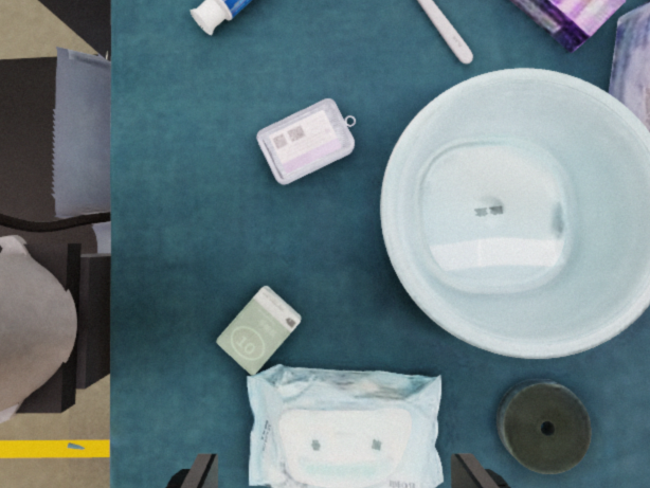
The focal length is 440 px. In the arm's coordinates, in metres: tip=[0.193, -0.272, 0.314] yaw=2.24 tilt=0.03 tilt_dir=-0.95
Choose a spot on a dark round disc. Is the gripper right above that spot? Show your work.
Dark round disc: at (519, 427)
Going straight down, the gripper lands at: (323, 325)
Offset right in the picture: about 0.193 m
Offset up in the picture: about -0.096 m
Picture right, in the arm's axes = (cos(yaw), sin(yaw)) = (cos(2.24), sin(2.24)) = (-0.620, 0.784)
Picture up, in the arm's axes = (-sin(yaw), cos(yaw)) = (-0.784, -0.620)
Move = offset right * picture right + offset up * picture up = 0.193 * (-0.620, 0.784) + (-0.096) * (-0.784, -0.620) = (-0.044, 0.211) m
Goal = tip + move = (0.193, -0.272) + (-0.044, 0.211) = (0.149, -0.061) m
Length of the move = sqrt((-0.044)^2 + 0.211^2) = 0.216 m
Lined up (within 0.02 m)? 0.216 >= 0.02, so no
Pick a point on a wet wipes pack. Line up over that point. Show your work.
Wet wipes pack: at (377, 419)
Going straight down, the gripper lands at: (323, 325)
Offset right in the picture: about 0.049 m
Offset up in the picture: about -0.075 m
Picture right, in the arm's axes = (cos(yaw), sin(yaw)) = (cos(2.24), sin(2.24)) = (-0.620, 0.784)
Picture up, in the arm's axes = (-sin(yaw), cos(yaw)) = (-0.784, -0.620)
Move = offset right * picture right + offset up * picture up = 0.049 * (-0.620, 0.784) + (-0.075) * (-0.784, -0.620) = (0.028, 0.085) m
Goal = tip + move = (0.193, -0.272) + (0.028, 0.085) = (0.221, -0.187) m
Length of the move = sqrt(0.028^2 + 0.085^2) = 0.089 m
Lined up before moving (within 0.02 m)? 0.089 >= 0.02, so no
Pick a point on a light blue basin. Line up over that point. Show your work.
Light blue basin: at (529, 256)
Going straight down, the gripper lands at: (323, 325)
Offset right in the picture: about 0.218 m
Offset up in the picture: about 0.072 m
Picture right, in the arm's axes = (cos(yaw), sin(yaw)) = (cos(2.24), sin(2.24)) = (-0.620, 0.784)
Picture up, in the arm's axes = (-sin(yaw), cos(yaw)) = (-0.784, -0.620)
Move = offset right * picture right + offset up * picture up = 0.218 * (-0.620, 0.784) + 0.072 * (-0.784, -0.620) = (-0.192, 0.126) m
Goal = tip + move = (0.193, -0.272) + (-0.192, 0.126) = (0.001, -0.146) m
Length of the move = sqrt((-0.192)^2 + 0.126^2) = 0.230 m
Lined up before moving (within 0.02 m)? 0.230 >= 0.02, so no
